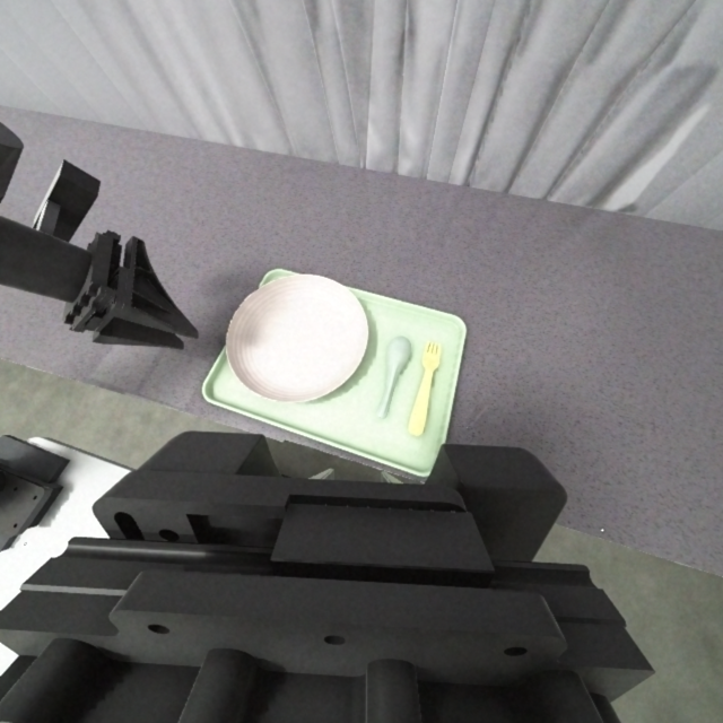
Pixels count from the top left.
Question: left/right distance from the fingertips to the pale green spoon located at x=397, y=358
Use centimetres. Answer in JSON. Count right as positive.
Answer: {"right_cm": 5.0}

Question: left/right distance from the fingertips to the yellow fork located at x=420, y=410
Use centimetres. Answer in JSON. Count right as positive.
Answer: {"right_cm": 8.4}

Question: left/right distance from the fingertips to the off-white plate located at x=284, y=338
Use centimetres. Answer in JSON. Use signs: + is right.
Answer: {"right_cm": -13.6}

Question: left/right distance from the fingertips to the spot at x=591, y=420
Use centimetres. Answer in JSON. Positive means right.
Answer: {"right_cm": 34.2}

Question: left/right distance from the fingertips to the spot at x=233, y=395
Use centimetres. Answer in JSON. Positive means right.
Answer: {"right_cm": -20.3}

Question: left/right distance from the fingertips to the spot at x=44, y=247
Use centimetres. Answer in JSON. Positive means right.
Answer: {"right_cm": -27.9}

